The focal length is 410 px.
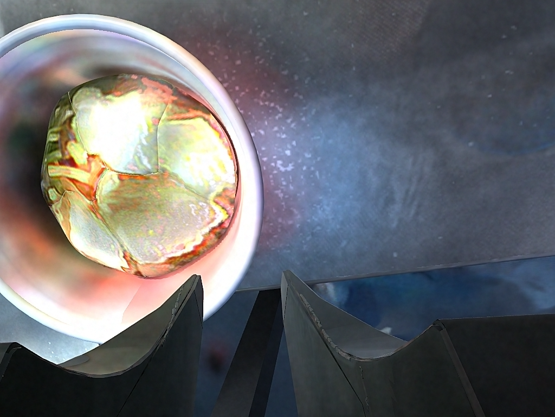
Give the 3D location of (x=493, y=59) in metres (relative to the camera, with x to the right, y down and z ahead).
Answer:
(0.130, -0.090, 0.248)

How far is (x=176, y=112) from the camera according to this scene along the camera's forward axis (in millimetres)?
223

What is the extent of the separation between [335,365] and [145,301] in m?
0.192

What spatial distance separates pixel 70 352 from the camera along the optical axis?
1.569 feet

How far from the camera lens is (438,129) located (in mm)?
261

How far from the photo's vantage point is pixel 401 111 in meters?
0.261

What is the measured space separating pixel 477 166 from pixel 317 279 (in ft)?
0.425

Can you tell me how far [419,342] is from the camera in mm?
41

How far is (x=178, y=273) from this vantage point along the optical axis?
261mm

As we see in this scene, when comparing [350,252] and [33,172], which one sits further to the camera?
[350,252]

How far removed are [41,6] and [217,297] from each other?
0.758 ft

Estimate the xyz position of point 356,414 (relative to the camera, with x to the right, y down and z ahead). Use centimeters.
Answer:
(1.2, 3.2, 6.3)

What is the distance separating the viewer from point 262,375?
1.996 ft

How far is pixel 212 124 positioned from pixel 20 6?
169 mm

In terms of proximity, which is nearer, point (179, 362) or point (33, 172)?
point (179, 362)

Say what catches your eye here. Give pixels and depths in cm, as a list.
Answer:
- food (108, 130): 22.3 cm

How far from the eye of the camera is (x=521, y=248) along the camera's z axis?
0.271m

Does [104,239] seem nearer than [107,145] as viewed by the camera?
No
